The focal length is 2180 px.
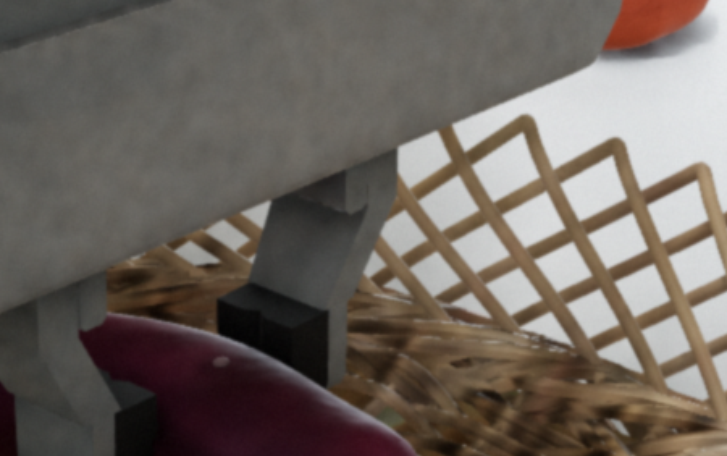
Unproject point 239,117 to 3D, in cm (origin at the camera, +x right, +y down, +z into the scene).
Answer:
(-1.9, -1.7, 32.9)

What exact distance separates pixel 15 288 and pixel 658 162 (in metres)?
0.301

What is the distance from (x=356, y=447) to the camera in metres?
0.336

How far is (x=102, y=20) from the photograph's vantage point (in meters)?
0.302

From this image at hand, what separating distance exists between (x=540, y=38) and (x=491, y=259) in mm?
138

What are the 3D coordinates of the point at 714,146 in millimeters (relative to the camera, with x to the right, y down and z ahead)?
(94, -22, 586)

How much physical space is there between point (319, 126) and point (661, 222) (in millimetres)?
210

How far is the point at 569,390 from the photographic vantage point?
1.296ft

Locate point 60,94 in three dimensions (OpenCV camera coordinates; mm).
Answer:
(-41, -18, 299)

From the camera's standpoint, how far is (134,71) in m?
0.309

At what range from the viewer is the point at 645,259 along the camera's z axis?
404 millimetres

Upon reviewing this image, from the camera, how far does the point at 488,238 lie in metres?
0.528

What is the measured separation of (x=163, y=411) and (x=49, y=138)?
6.8 centimetres

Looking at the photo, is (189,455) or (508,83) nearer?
(189,455)

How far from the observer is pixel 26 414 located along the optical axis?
34.6 cm

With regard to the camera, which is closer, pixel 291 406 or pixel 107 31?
pixel 107 31

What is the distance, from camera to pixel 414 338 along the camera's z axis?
41.7 cm

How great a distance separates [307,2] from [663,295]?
188 mm

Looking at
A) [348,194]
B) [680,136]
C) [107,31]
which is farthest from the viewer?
[680,136]

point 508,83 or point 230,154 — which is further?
point 508,83

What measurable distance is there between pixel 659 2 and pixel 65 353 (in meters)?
0.357

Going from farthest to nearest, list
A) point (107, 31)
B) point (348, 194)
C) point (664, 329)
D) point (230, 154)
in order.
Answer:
1. point (664, 329)
2. point (348, 194)
3. point (230, 154)
4. point (107, 31)

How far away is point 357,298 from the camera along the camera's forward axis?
427 millimetres
